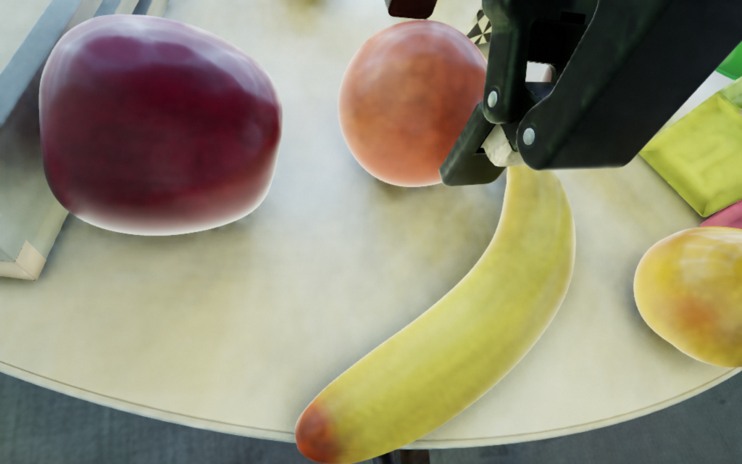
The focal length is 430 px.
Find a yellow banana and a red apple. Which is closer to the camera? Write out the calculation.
Yellow banana: pixel (519, 286), depth: about 16.1 cm
Red apple: pixel (117, 165), depth: about 12.5 cm
Depths: 12.5 < 16.1
Closer to the camera: red apple
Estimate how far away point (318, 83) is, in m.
0.24
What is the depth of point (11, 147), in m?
0.14
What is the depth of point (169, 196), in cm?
13.3
